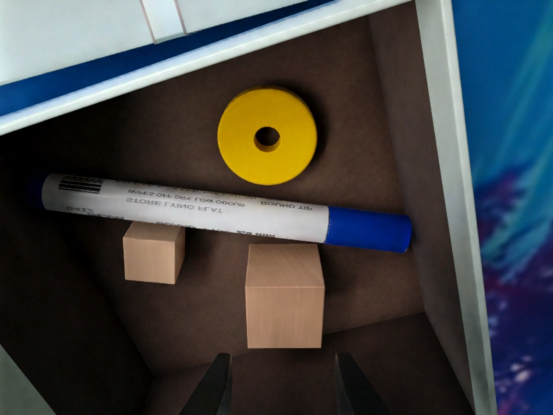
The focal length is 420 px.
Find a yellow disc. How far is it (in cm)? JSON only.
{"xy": [241, 135], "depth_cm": 15.0}
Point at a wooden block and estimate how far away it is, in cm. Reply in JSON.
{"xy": [297, 300], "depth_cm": 15.5}
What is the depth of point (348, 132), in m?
0.158
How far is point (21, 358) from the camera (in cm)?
13.8
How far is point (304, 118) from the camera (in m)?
0.148
